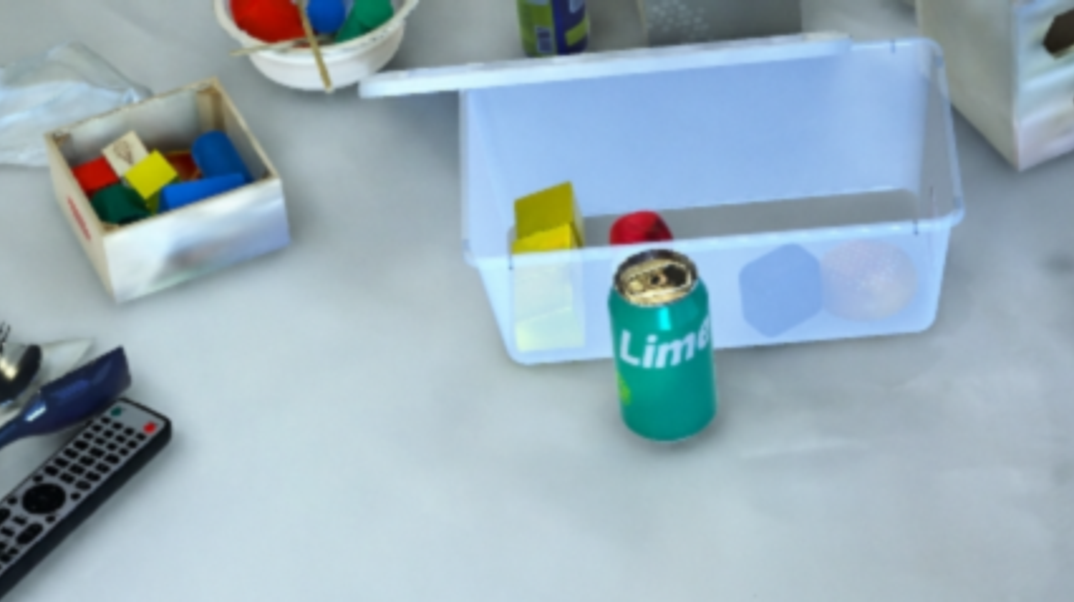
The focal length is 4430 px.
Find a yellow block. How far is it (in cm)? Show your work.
Pixel: (548, 207)
Edges: (514, 215), (582, 215)
Span in pixels = 582 - 514 = 68 px
Physical span ≈ 4.7 cm
Distance from the camera = focal length × physical span / span in pixels = 4430 × 4.7 / 68 = 306.2 cm
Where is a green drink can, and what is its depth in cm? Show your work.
Pixel: (666, 384)
Edges: (652, 249), (673, 440)
Span in pixels = √((673 - 652)² + (440 - 249)²) = 192 px
Physical span ≈ 12.6 cm
Distance from the camera = focal length × physical span / span in pixels = 4430 × 12.6 / 192 = 290.7 cm
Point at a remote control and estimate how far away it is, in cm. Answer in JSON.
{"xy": [39, 499], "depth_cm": 288.1}
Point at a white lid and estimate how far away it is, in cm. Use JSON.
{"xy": [651, 59], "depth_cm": 296.8}
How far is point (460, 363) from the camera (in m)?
2.963
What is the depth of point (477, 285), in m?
3.019
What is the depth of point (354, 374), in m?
2.969
